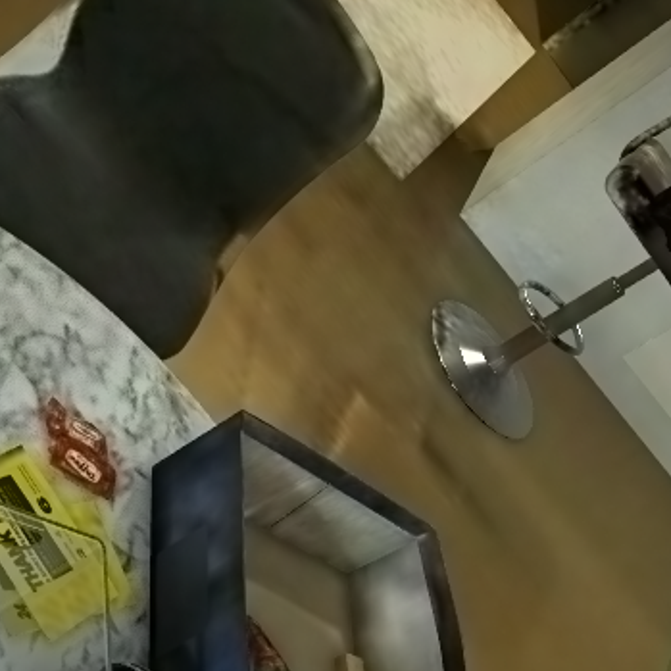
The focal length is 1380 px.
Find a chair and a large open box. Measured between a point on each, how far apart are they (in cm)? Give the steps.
Chair: at (162, 150), depth ≈ 206.6 cm
Large open box: at (343, 583), depth ≈ 140.0 cm
Offset across the image ≈ 60.6 cm
Depth offset = 206.6 - 140.0 = 66.6 cm
Straight-line distance = √(offset across the image² + depth offset²) = √(60.6² + 66.6²) = 90.0 cm
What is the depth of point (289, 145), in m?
2.05
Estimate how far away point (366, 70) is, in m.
1.98
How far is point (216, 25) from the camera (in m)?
2.01
